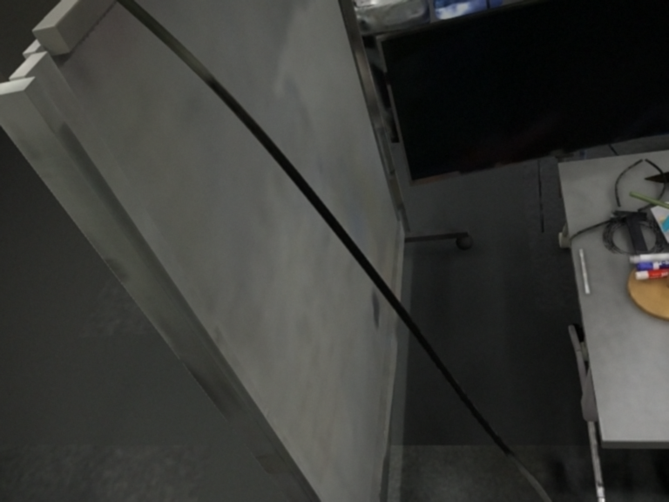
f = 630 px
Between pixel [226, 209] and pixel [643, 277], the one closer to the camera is pixel [226, 209].
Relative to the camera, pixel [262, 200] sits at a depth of 115.5 centimetres.
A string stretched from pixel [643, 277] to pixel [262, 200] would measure 77.2 centimetres.
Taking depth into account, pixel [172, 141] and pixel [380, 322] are 125.0 centimetres apart.
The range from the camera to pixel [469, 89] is 124.3 centimetres.
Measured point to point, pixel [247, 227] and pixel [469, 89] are 52.5 centimetres apart.
